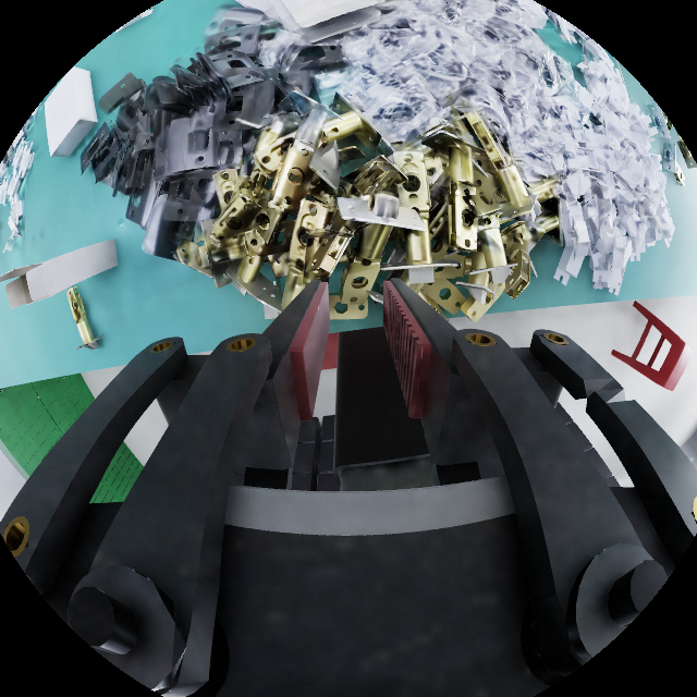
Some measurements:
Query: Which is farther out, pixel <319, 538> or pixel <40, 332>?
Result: That would be pixel <40, 332>.
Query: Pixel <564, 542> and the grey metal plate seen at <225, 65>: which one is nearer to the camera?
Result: Looks like pixel <564, 542>.
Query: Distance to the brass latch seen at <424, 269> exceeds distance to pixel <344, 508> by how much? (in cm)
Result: Around 16.2 cm, I think.
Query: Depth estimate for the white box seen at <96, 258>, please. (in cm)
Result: It's roughly 19.5 cm from the lens.
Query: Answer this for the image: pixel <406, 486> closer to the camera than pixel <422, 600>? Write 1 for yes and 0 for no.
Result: 0
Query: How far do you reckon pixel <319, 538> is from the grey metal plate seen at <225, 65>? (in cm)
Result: 30.4 cm
